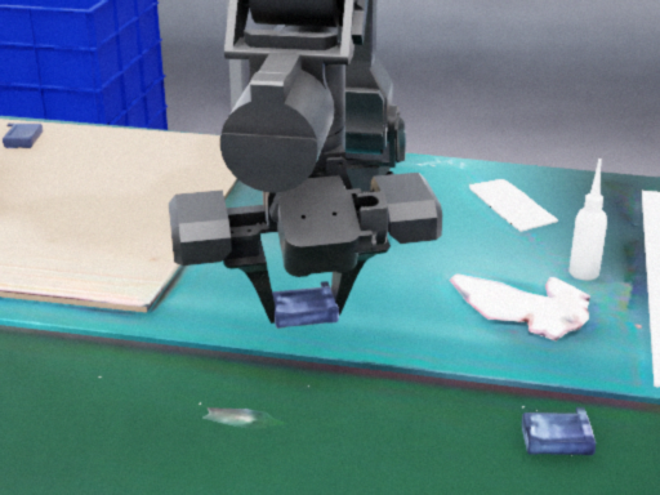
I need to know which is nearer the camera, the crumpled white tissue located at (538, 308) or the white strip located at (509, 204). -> Looks like the crumpled white tissue.
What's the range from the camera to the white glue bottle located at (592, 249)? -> I'd say 895 mm.
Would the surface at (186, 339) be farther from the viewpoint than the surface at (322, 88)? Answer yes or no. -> Yes.
